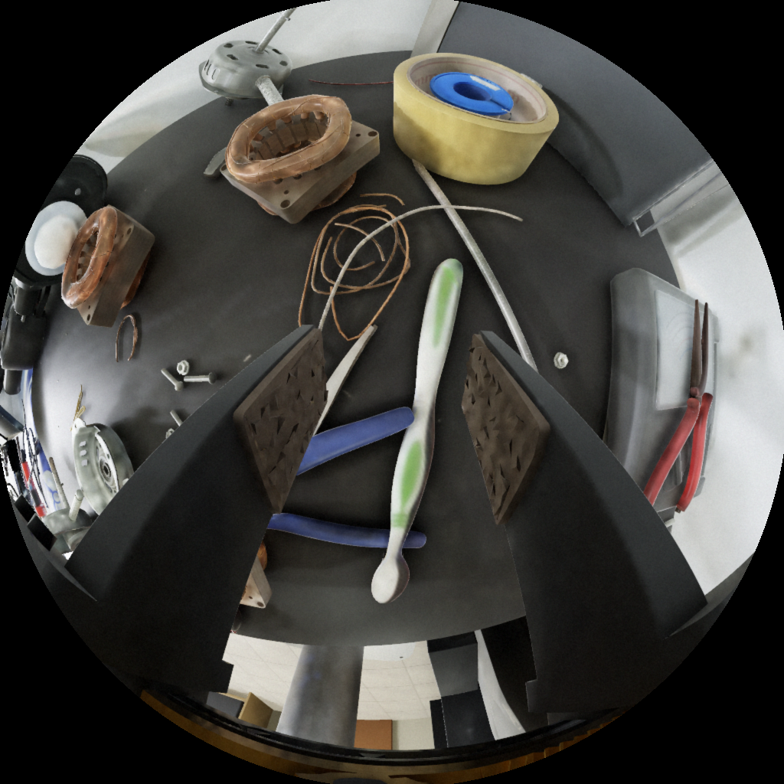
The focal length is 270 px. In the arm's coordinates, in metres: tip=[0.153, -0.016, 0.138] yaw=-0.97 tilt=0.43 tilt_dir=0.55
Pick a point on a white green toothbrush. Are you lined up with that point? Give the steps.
White green toothbrush: at (420, 435)
Spot straight below the gripper: (394, 369)
Gap right in the image ≈ 0.015 m
Gap up in the image ≈ -0.032 m
Image right, in the arm's axes = (cos(yaw), sin(yaw)) = (cos(-0.97), sin(-0.97)) = (0.565, -0.825)
Image up, in the arm's axes = (-sin(yaw), cos(yaw)) = (0.825, 0.565)
Move = gap right × image right + gap up × image up = 0.015 × (0.565, -0.825) + (-0.032) × (0.825, 0.565) = (-0.018, -0.030) m
Goal = tip + move = (0.153, -0.016) + (-0.018, -0.030) = (0.135, -0.046) m
Length of the move = √((-0.018)² + (-0.030)²) = 0.035 m
Lined up (within 0.02 m)? 0.035 ≥ 0.02, so no
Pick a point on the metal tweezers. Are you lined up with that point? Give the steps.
Metal tweezers: at (349, 359)
Spot straight below the gripper: (394, 369)
Gap right in the image ≈ -0.022 m
Gap up in the image ≈ 0.004 m
Image right, in the arm's axes = (cos(yaw), sin(yaw)) = (cos(-0.97), sin(-0.97)) = (0.565, -0.825)
Image up, in the arm's axes = (-sin(yaw), cos(yaw)) = (0.825, 0.565)
Move = gap right × image right + gap up × image up = -0.022 × (0.565, -0.825) + 0.004 × (0.825, 0.565) = (-0.009, 0.020) m
Goal = tip + move = (0.153, -0.016) + (-0.009, 0.020) = (0.144, 0.004) m
Length of the move = √((-0.009)² + 0.020²) = 0.022 m
Lined up (within 0.02 m)? 0.022 ≥ 0.02, so no
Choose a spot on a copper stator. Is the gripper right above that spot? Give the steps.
Copper stator: at (293, 140)
Spot straight below the gripper: (394, 369)
Gap right in the image ≈ -0.068 m
Gap up in the image ≈ 0.143 m
Image right, in the arm's axes = (cos(yaw), sin(yaw)) = (cos(-0.97), sin(-0.97)) = (0.565, -0.825)
Image up, in the arm's axes = (-sin(yaw), cos(yaw)) = (0.825, 0.565)
Move = gap right × image right + gap up × image up = -0.068 × (0.565, -0.825) + 0.143 × (0.825, 0.565) = (0.080, 0.137) m
Goal = tip + move = (0.153, -0.016) + (0.080, 0.137) = (0.233, 0.121) m
Length of the move = √(0.080² + 0.137²) = 0.159 m
Lined up (within 0.02 m)? 0.159 ≥ 0.02, so no
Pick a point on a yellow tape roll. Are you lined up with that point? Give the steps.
Yellow tape roll: at (426, 132)
Spot straight below the gripper: (394, 369)
Gap right in the image ≈ 0.012 m
Gap up in the image ≈ 0.129 m
Image right, in the arm's axes = (cos(yaw), sin(yaw)) = (cos(-0.97), sin(-0.97)) = (0.565, -0.825)
Image up, in the arm's axes = (-sin(yaw), cos(yaw)) = (0.825, 0.565)
Move = gap right × image right + gap up × image up = 0.012 × (0.565, -0.825) + 0.129 × (0.825, 0.565) = (0.113, 0.063) m
Goal = tip + move = (0.153, -0.016) + (0.113, 0.063) = (0.266, 0.047) m
Length of the move = √(0.113² + 0.063²) = 0.129 m
Lined up (within 0.02 m)? 0.129 ≥ 0.02, so no
